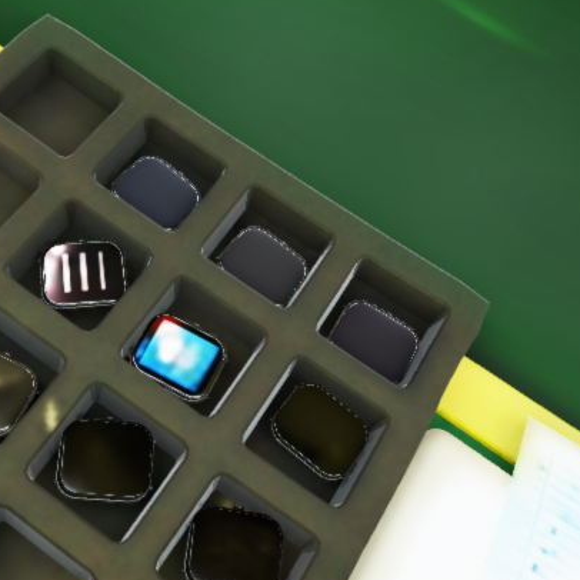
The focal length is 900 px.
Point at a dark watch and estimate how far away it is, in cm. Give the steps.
Position in the image: (299, 432)
Opposite edges: (284, 404), (355, 459)
Size in the image = √((355 - 284)² + (459 - 404)²) = 90 px
Physical size ≈ 4.8 cm
Distance = focal length × physical size / size in the image = 900 × 4.8 / 90 = 48.0 cm
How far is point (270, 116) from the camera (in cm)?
62.4
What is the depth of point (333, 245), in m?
0.53
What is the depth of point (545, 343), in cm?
57.0
